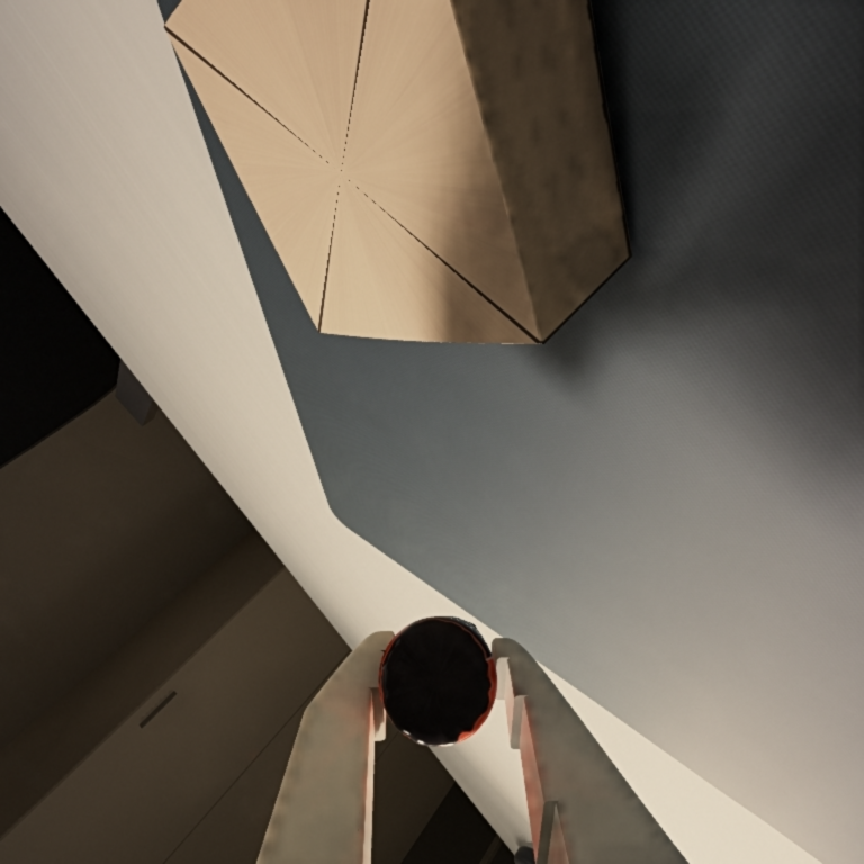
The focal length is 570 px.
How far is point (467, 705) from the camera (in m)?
0.088
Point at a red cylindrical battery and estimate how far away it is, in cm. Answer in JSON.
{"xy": [458, 674], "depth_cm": 8.9}
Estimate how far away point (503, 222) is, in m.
0.083
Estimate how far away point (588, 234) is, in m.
0.097
